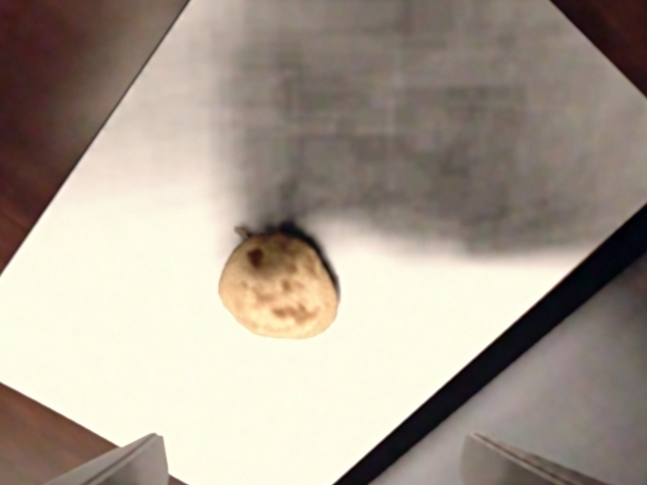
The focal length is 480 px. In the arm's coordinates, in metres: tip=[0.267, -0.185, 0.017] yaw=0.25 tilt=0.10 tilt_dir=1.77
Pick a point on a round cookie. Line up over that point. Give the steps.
Round cookie: at (263, 298)
Spot straight below the gripper: (303, 283)
Offset right in the picture ~ -0.013 m
Offset up in the picture ~ -0.005 m
Picture right, in the arm's axes = (cos(yaw), sin(yaw)) = (cos(0.25), sin(0.25)) = (0.969, 0.247)
Picture up, in the arm's axes = (-sin(yaw), cos(yaw)) = (-0.247, 0.969)
Move = offset right * picture right + offset up * picture up = -0.013 * (0.969, 0.247) + (-0.005) * (-0.247, 0.969) = (-0.011, -0.008) m
Target = tip + move = (0.267, -0.185) + (-0.011, -0.008) = (0.256, -0.193) m
Distance to move = sqrt((-0.011)**2 + (-0.008)**2) = 0.014 m
Lined up before moving (within 0.02 m)? 0.014 < 0.02, so yes
